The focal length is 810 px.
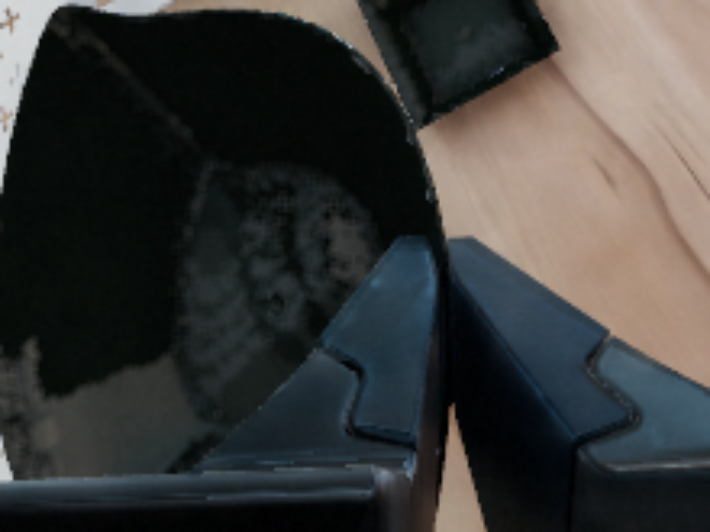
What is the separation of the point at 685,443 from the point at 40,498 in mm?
42

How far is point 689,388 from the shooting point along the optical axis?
6.3cm

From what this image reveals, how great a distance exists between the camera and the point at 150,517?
0.034 m

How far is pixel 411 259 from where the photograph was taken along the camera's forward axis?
0.316 ft

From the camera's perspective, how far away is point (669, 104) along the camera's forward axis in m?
0.278

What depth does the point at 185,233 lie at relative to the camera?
149mm

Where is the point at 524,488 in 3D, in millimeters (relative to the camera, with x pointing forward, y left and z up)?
(72, -15, -19)

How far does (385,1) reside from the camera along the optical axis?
1.034 feet

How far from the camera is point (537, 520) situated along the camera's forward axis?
69mm

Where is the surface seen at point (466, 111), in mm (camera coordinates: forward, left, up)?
(312, -45, 62)

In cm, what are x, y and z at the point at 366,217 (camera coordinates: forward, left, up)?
(13.0, -0.2, 0.8)

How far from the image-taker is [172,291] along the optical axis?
0.150 meters

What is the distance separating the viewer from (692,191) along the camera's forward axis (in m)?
0.275
